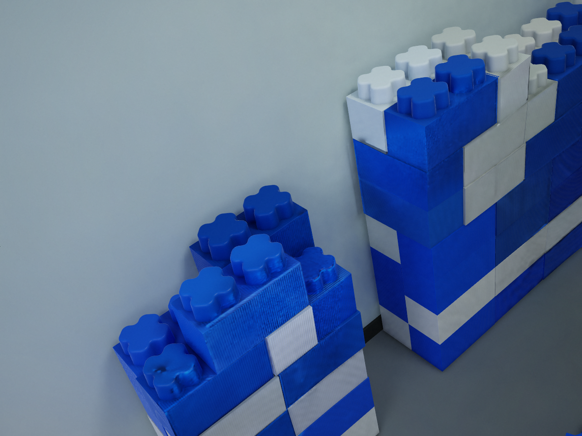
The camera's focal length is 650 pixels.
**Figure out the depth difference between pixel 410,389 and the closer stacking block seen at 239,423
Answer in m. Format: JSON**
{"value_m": 0.62}

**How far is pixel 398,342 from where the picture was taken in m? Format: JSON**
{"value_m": 2.51}

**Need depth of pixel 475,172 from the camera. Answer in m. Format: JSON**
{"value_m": 1.97}

